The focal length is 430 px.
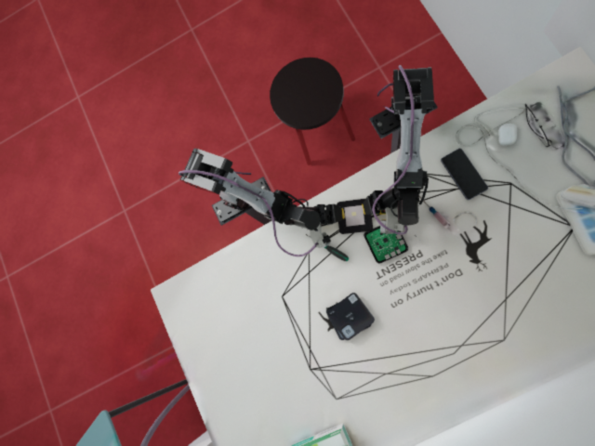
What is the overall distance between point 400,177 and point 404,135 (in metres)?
0.122

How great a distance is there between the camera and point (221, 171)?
1.090 metres

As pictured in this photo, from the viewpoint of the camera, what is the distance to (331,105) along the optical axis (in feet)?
5.959

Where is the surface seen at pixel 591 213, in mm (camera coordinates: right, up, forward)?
(859, 29, 1260)

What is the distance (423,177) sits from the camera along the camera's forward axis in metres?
1.159

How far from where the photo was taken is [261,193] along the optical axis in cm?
117.5

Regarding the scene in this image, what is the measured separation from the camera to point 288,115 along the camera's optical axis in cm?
184.4

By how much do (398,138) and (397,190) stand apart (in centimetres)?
43.4

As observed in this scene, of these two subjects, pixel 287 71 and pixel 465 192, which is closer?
pixel 465 192

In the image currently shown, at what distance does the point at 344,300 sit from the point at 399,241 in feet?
0.838

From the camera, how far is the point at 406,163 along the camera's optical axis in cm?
112.5

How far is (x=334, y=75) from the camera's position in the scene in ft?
6.025

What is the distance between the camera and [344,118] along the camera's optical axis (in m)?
1.977

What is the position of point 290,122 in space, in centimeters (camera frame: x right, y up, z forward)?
(-3.0, 43.0, 183.7)

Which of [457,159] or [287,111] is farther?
[287,111]

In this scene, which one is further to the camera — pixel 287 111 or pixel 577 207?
pixel 287 111

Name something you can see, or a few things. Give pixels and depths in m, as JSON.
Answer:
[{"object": "phone", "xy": [458, 171], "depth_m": 1.370}]

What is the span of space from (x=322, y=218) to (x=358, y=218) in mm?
150
